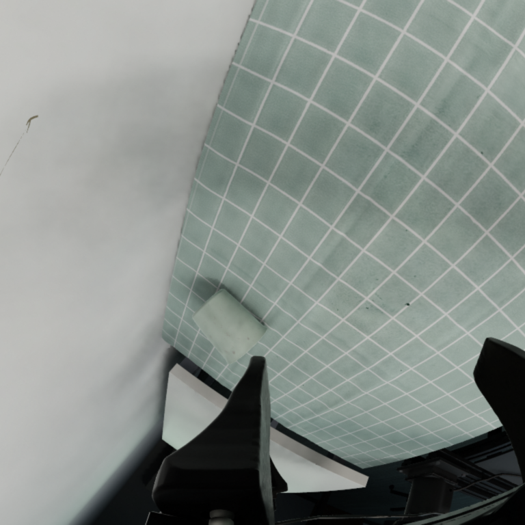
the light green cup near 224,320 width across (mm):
83
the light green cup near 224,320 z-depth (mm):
360
